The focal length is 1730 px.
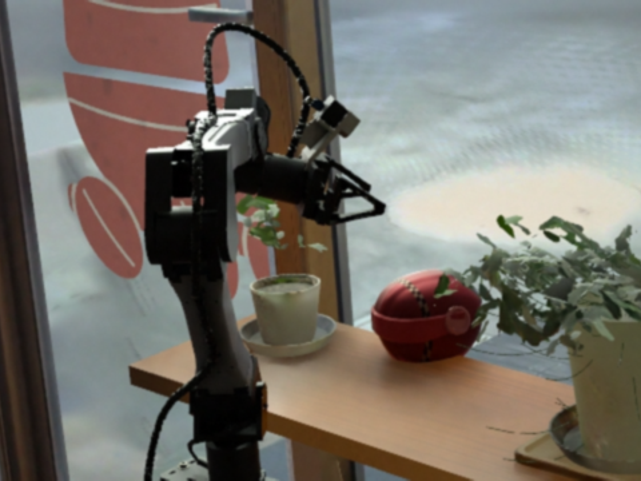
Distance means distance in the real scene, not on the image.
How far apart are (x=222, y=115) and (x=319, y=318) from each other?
611 millimetres

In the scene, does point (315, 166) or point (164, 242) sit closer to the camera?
point (164, 242)

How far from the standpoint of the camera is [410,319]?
7.876 feet

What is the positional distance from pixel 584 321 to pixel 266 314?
0.676m

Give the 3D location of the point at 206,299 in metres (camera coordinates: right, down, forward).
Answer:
(-0.126, 0.065, 1.911)

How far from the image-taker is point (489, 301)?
2.101 meters

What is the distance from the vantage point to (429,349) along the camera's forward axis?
2.419 m

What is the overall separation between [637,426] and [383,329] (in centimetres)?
49.2

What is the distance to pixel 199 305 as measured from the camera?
1.904m

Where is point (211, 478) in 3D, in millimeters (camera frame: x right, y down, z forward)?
(-129, 282, 2052)

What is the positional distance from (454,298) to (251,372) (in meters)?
0.476

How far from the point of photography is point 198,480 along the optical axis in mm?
2090

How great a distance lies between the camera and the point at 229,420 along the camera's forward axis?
2.042m

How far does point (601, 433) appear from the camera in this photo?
80.73 inches

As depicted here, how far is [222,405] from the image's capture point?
2024mm

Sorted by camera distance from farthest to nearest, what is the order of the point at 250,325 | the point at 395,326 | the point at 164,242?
1. the point at 250,325
2. the point at 395,326
3. the point at 164,242

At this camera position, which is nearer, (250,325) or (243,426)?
(243,426)
